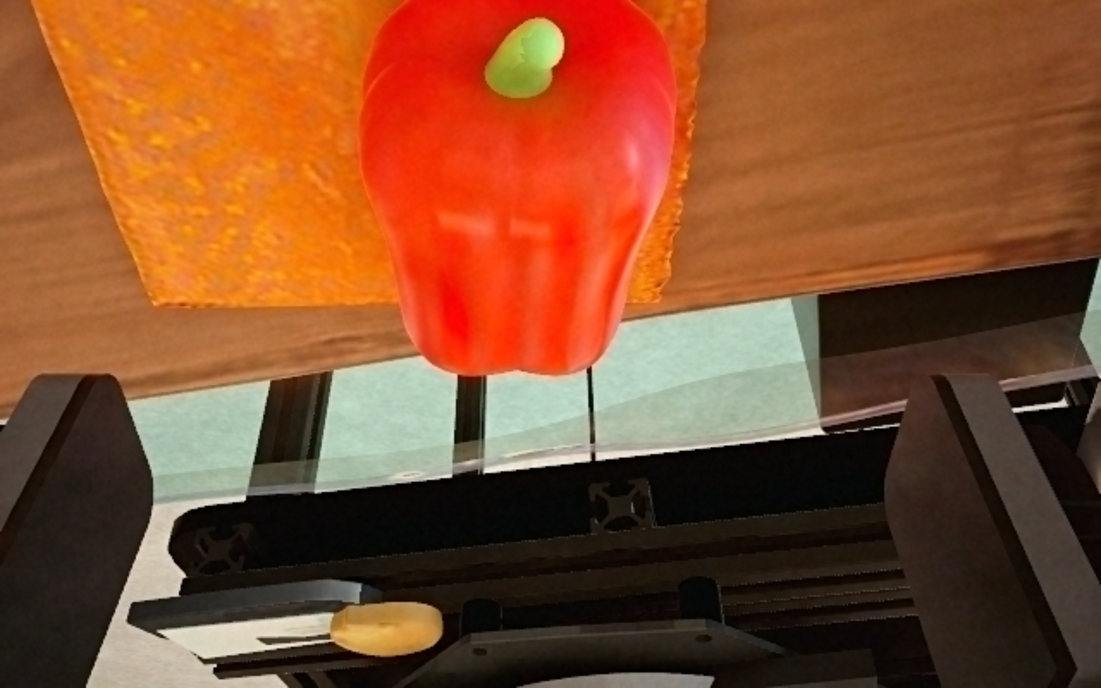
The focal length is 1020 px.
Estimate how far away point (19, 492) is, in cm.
9.3
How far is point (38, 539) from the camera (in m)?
0.093
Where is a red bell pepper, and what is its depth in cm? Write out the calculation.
Pixel: (513, 129)
Endpoints: (364, 188), (665, 188)
Span in pixels = 665 − 364 = 301 px
Real span ≈ 4.3 cm
Distance = focal length × real span ÷ span in pixels = 1020 × 4.3 ÷ 301 = 14.6 cm
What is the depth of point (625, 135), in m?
0.139
